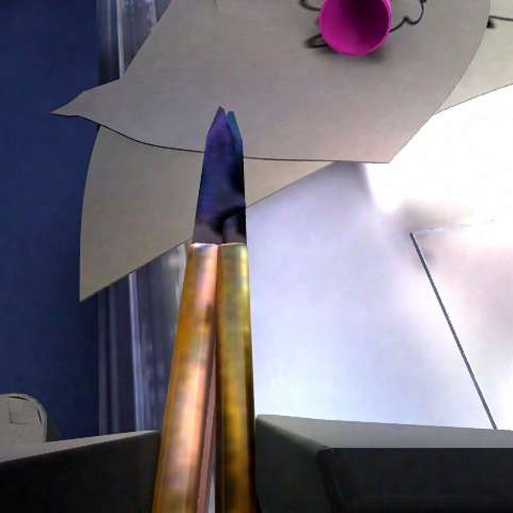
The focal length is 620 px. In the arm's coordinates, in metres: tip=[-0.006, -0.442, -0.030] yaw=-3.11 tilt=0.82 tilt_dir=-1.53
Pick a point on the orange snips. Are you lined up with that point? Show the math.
Orange snips: at (219, 312)
Going straight down, the gripper lands at: (211, 474)
Gap right in the image ≈ 0.001 m
Gap up in the image ≈ 0.026 m
Image right, in the arm's axes = (cos(yaw), sin(yaw)) = (cos(-3.11), sin(-3.11)) = (-1.000, -0.032)
Image up, in the arm's axes = (-sin(yaw), cos(yaw)) = (0.032, -1.000)
Move = gap right · image right + gap up · image up = 0.001 · (-1.000, -0.032) + 0.026 · (0.032, -1.000) = (0.000, -0.026) m
Goal = tip + move = (-0.006, -0.442) + (0.000, -0.026) = (-0.006, -0.468) m
Distance to move = √(0.000² + (-0.026)²) = 0.026 m
Lined up (within 0.02 m)? 0.026 ≥ 0.02, so no
